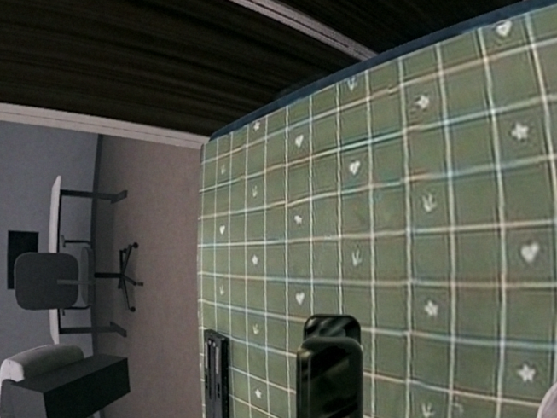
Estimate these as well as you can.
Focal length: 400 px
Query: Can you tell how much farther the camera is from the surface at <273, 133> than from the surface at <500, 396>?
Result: 11.5 in
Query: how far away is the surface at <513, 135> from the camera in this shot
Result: 11.2 in
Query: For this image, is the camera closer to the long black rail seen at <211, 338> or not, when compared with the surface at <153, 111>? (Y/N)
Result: Y
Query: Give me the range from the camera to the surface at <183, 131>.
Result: 46.6 in
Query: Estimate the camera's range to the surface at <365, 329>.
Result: 15.6 in
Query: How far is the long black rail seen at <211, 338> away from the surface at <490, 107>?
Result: 20.9 in
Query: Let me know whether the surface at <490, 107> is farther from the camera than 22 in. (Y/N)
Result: N
